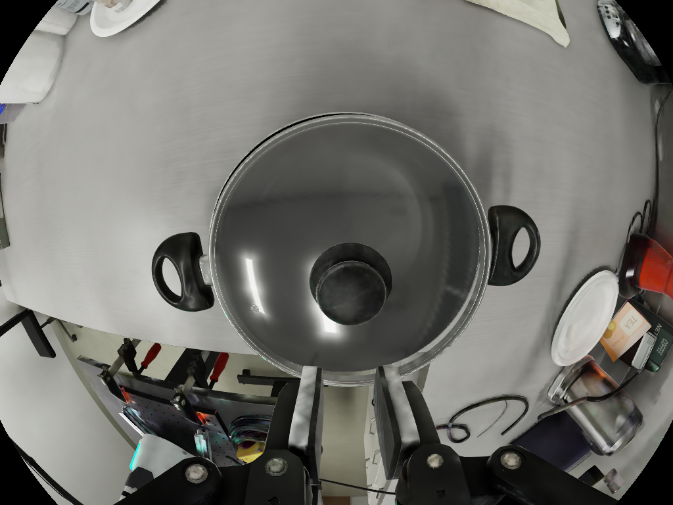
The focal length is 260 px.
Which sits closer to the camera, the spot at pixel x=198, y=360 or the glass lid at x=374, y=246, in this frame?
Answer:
glass lid at x=374, y=246
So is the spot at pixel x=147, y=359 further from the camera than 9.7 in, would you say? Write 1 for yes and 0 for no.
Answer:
1
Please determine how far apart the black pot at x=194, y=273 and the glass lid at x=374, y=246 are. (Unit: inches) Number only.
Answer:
6.4
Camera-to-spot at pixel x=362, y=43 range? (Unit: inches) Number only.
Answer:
9.3
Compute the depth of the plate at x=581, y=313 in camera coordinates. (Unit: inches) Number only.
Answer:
14.1
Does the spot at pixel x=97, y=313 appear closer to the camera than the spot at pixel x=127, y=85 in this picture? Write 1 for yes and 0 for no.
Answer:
0
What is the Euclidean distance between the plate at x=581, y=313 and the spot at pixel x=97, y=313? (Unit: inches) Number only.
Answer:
40.0
